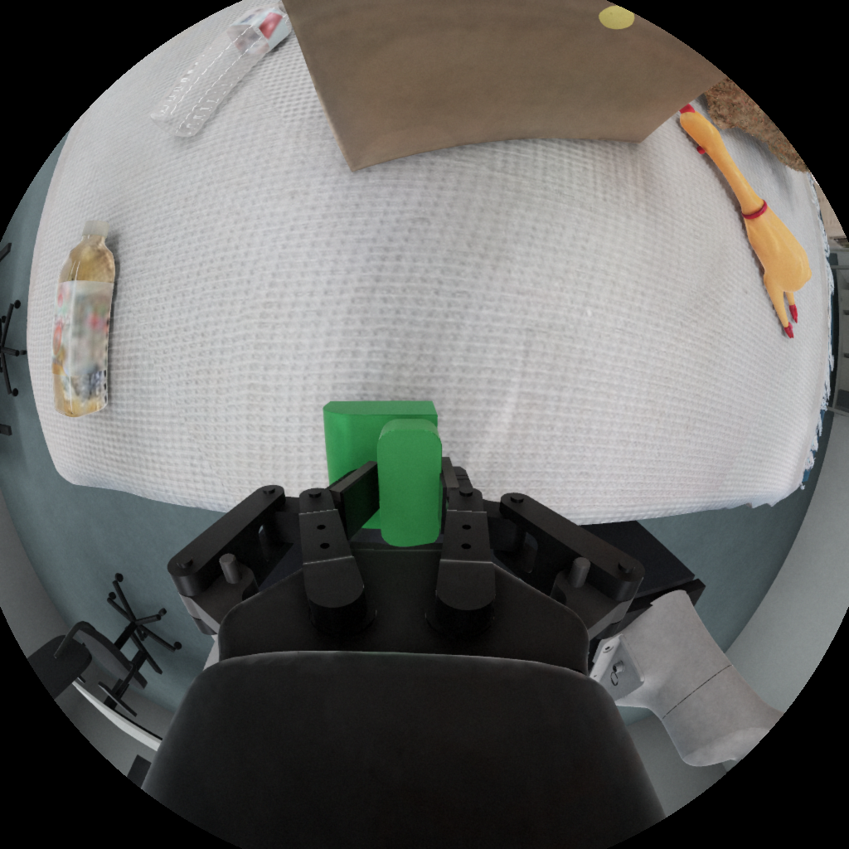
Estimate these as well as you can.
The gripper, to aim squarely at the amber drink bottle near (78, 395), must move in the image up.
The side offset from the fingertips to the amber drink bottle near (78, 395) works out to 31.4 cm to the left.
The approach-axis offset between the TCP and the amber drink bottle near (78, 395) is 4.0 cm.
